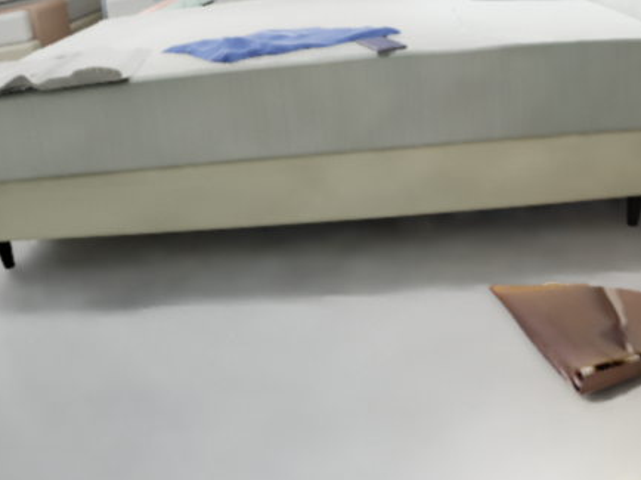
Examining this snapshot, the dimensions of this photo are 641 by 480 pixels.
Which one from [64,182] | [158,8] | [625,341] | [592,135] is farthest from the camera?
[158,8]

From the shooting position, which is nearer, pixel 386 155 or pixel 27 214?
pixel 386 155

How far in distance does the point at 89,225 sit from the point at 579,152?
4.243 ft

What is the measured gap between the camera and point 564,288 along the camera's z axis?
1488mm

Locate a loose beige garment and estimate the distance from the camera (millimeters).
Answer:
(114,70), 1520 millimeters

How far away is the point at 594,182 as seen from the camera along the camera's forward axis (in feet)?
5.394

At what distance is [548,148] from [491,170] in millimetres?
156

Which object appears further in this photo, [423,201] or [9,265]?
[9,265]

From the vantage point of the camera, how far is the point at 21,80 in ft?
5.043

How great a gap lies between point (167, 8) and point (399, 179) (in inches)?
76.82

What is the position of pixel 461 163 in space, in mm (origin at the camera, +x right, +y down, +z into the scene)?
(347, -186, 1634)

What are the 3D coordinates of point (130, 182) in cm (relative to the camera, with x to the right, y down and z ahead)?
(-48.7, -14.4, 168.8)

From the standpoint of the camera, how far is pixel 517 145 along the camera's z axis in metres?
1.608

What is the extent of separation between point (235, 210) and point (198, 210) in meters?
0.096

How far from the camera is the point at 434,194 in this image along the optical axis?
65.90 inches

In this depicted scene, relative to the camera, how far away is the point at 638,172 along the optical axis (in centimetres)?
162.7

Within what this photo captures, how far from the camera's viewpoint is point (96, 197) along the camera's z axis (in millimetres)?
1711

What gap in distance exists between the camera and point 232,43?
1635mm
